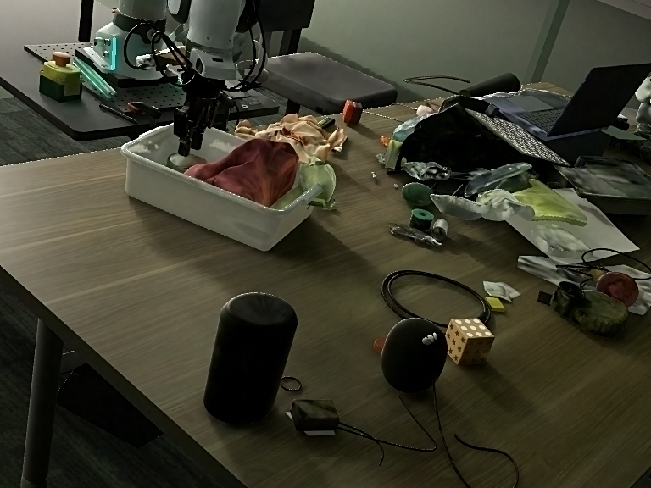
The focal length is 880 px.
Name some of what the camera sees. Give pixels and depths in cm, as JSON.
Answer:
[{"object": "white cloth", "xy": [508, 203], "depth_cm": 187.6}, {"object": "black speaker", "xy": [254, 318], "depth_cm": 114.1}, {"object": "laptop", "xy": [607, 93], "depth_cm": 233.8}, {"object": "white plastic bin", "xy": [269, 228], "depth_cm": 160.8}, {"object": "black coiled cable", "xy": [417, 273], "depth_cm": 169.2}]

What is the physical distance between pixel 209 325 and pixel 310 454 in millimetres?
306

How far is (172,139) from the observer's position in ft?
6.00

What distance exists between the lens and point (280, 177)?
5.845ft

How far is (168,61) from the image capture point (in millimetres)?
1640

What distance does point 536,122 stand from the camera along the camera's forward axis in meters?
2.38

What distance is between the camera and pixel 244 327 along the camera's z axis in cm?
112.6

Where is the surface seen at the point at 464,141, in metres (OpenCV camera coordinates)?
(0.331, -0.246, 2.102)

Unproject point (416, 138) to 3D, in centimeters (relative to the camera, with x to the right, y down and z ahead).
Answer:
(21.9, -25.4, 211.5)

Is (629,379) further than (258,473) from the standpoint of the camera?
Yes

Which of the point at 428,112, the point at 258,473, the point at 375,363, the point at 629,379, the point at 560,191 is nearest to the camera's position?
the point at 258,473

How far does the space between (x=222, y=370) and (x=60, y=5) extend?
1.85m

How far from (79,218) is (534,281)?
90.9 centimetres

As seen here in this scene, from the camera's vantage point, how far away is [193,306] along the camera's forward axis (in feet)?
4.69

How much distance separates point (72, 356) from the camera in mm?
2369

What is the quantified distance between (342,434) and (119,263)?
51.0 cm

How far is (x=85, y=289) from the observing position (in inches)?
55.07

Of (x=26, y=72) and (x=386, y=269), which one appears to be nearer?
(x=386, y=269)
